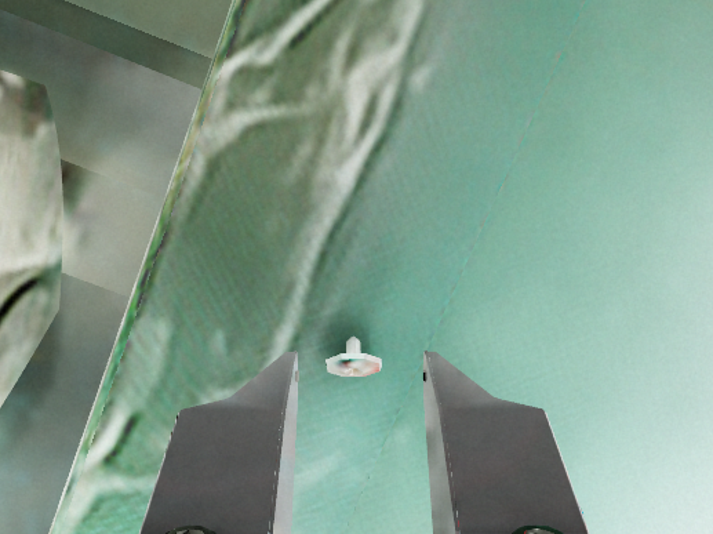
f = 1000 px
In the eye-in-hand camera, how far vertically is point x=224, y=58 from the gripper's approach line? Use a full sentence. In the gripper's frame, point x=224, y=58 sits relative to its pointing line, up or down, at 4.5 cm up.
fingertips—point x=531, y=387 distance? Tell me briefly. Point x=531, y=387 lies roughly 3.1 cm from the fingertips.
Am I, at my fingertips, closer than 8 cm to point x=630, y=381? Yes
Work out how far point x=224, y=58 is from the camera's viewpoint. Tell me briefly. Measured from the camera, point x=224, y=58 is 14.9 cm away.
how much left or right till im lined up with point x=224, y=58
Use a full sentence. Seen from the wrist camera, point x=224, y=58 is offset from the fingertips by 2.1 cm left.
